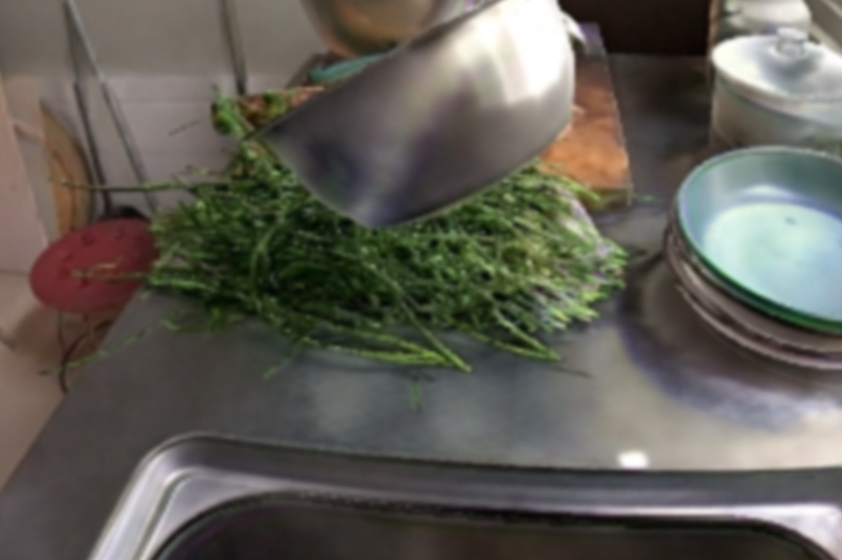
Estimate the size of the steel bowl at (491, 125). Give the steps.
Actual size ≈ 12.9 cm
Edge pixels: (309, 193), (571, 48)
Size in the image = √((571 − 309)² + (193 − 48)²) = 299 px
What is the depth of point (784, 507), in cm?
31.2
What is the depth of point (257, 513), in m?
0.377
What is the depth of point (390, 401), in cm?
41.6
